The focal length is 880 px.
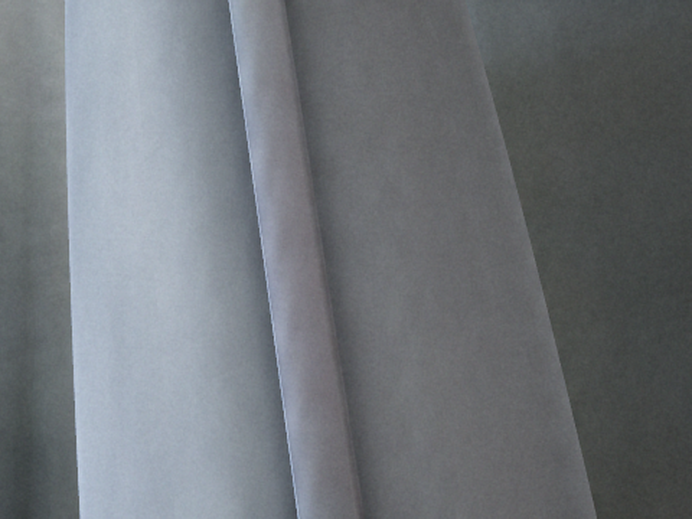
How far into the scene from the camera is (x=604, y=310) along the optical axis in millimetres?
377

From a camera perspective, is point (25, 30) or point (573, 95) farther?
point (25, 30)

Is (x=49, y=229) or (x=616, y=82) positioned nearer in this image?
(x=616, y=82)

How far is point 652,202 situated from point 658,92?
45 millimetres

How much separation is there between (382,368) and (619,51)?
327 millimetres

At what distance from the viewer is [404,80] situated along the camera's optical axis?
0.348 feet

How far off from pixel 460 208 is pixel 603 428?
294 millimetres

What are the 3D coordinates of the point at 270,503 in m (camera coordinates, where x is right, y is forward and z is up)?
(-0.007, 0.084, -0.023)

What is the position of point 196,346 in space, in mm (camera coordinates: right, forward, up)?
(-15, 92, -9)

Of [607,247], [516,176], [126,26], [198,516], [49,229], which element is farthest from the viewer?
[49,229]

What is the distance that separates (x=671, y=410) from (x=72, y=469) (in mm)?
286

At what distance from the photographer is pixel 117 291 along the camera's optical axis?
0.345ft

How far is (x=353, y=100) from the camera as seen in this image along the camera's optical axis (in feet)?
0.322

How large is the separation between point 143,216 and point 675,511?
30.6 centimetres

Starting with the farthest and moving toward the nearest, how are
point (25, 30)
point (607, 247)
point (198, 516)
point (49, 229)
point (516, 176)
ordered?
point (25, 30) > point (49, 229) > point (516, 176) > point (607, 247) > point (198, 516)

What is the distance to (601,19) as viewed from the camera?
38.6 cm

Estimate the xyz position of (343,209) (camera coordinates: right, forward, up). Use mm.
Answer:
(0, 92, 5)

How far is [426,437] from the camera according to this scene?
8.8 centimetres

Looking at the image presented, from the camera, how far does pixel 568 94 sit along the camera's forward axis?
0.400 metres

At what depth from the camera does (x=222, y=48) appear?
0.322 ft

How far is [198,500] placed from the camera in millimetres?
88

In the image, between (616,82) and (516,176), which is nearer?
(616,82)

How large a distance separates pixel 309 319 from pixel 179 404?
18 millimetres
